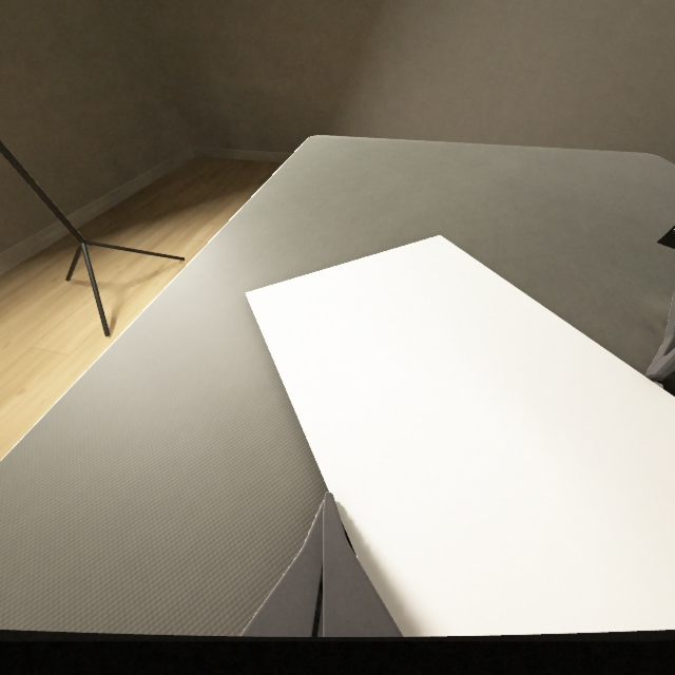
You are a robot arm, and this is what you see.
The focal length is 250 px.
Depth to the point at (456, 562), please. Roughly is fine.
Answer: 10 centimeters
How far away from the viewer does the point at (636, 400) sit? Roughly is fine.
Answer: 15 centimeters
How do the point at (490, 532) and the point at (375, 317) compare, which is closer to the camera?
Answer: the point at (490, 532)
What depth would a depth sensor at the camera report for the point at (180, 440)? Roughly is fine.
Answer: 14 centimeters
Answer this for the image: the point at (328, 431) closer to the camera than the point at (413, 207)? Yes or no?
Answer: yes
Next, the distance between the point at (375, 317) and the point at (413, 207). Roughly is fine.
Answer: 20 centimeters
